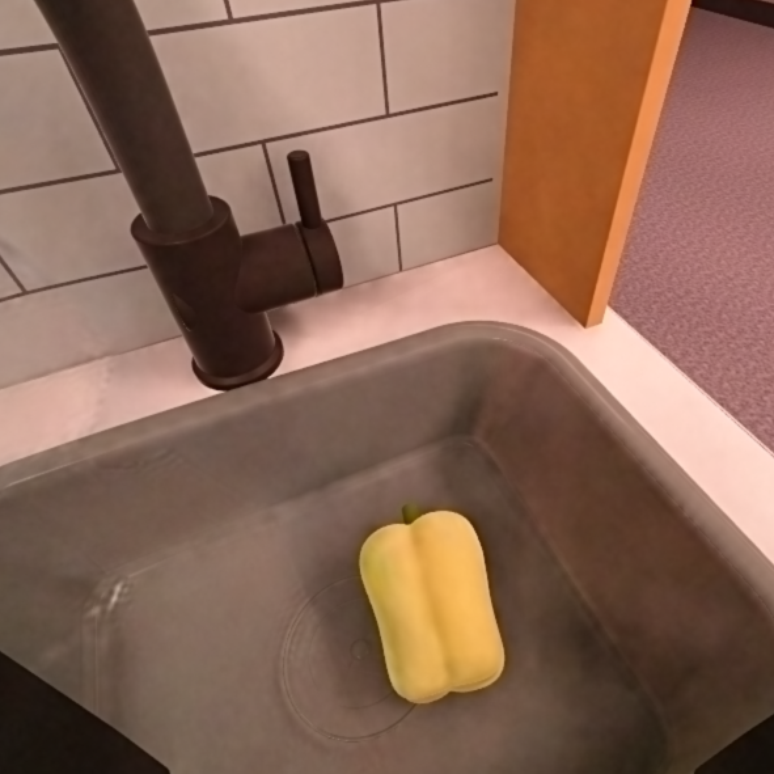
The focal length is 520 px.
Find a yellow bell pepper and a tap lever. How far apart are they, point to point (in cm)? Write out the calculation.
Yellow bell pepper: at (422, 612), depth ~ 16.9 cm
Tap lever: at (328, 261), depth ~ 18.9 cm
Difference in the image plane ~ 12.4 cm
Depth difference = 18.9 - 16.9 = 2.0 cm
Distance = sqrt(difference in the image plane**2 + depth difference**2) = sqrt(12.4**2 + 2.0**2) = 12.6 cm
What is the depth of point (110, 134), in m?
0.142
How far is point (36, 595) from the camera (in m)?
0.190
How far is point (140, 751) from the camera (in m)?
0.065
